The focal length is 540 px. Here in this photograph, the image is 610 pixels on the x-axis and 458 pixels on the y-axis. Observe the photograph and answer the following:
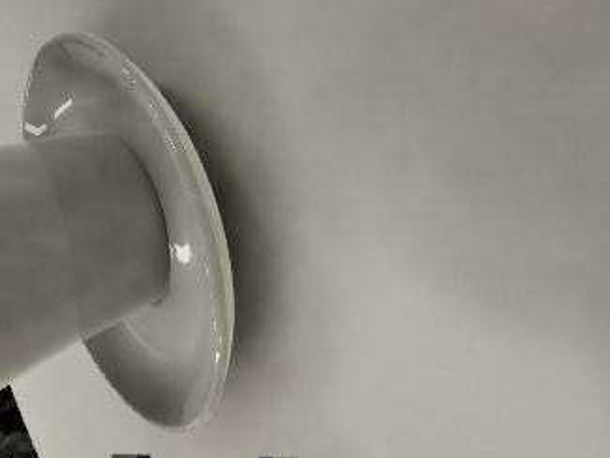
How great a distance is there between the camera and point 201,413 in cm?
14.9

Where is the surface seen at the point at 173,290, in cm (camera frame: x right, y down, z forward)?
(-4.2, 1.9, 16.9)

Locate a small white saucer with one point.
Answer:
[81,83]

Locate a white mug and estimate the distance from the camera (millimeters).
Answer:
[45, 231], 131 millimeters

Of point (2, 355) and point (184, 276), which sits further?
point (184, 276)

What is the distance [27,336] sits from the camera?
0.423 ft

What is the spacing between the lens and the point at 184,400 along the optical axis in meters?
0.172

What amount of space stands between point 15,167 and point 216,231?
2.41 inches

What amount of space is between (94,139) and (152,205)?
0.029 metres

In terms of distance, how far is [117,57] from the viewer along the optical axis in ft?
0.427

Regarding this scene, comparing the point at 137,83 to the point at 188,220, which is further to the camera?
the point at 188,220

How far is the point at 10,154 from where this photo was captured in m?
0.138

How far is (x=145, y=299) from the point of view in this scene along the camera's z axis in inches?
6.54

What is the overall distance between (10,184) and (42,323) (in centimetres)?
3.9

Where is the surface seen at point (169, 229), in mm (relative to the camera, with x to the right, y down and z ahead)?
(-41, 0, 160)

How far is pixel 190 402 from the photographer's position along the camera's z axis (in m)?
0.166

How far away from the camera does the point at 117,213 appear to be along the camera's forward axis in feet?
0.483

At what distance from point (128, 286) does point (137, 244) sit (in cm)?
1.3
